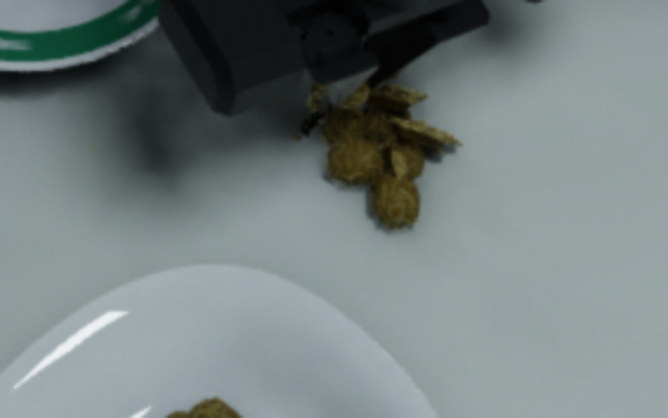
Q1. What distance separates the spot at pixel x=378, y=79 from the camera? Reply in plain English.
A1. Maybe 2.46 meters.

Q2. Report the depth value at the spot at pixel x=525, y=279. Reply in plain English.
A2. That's 2.48 meters.

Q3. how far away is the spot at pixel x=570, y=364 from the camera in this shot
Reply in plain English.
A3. It's roughly 2.46 meters from the lens.

